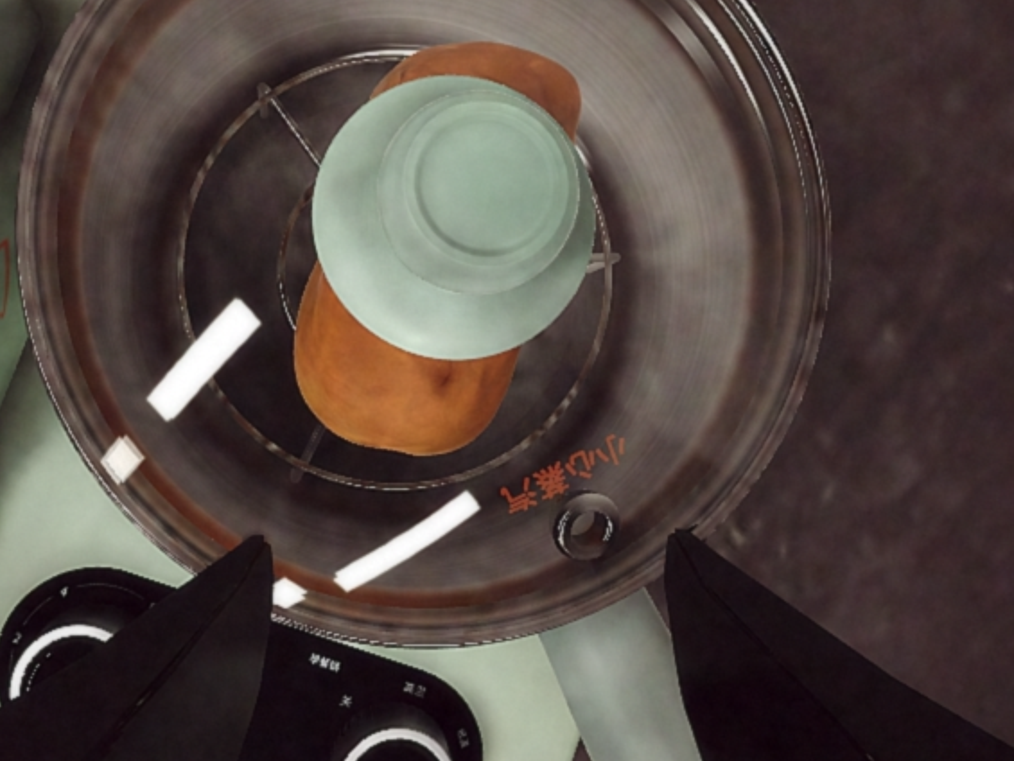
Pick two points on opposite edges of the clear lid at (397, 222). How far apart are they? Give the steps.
Actual size ≈ 15.5 cm
Endpoints: (62, 39), (785, 434)
Size in the image = sqrt((785 - 62)^2 + (434 - 39)^2) = 824 px
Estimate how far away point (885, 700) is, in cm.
8.5
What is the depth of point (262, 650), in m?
0.122
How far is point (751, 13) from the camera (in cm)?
18.6
